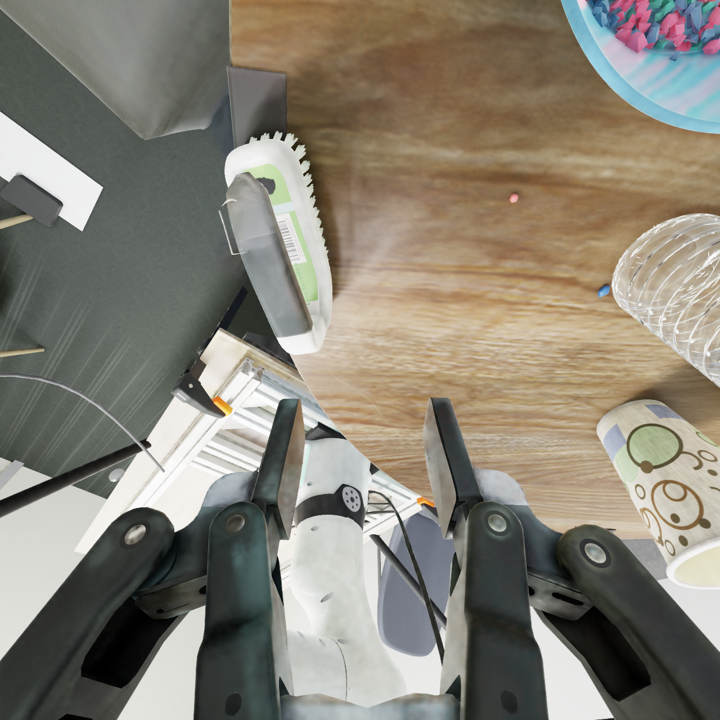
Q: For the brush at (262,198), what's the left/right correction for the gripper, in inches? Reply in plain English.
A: The arm's lateral step to align the jaws with the brush at (262,198) is 1.6 inches to the left.
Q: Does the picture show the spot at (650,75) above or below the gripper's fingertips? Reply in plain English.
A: The spot at (650,75) appears above the gripper's fingertips in the picture.
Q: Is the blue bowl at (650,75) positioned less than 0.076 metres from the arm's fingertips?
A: no
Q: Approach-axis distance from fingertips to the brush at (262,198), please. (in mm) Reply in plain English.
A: Looking down the gripper's axis, the fingertips are behind the brush at (262,198) by 61 millimetres.
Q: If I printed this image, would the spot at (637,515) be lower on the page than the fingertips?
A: Yes.
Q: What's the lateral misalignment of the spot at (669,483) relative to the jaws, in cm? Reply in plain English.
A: To be in line with the spot at (669,483), the fingertips should slide 20.7 centimetres to the right.
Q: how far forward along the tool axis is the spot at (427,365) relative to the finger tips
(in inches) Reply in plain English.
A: Counting only the direction the gripper points, the spot at (427,365) is ahead of the jaw tips by 4.8 inches.
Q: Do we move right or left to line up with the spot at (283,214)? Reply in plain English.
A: The spot at (283,214) lies to the gripper's left.
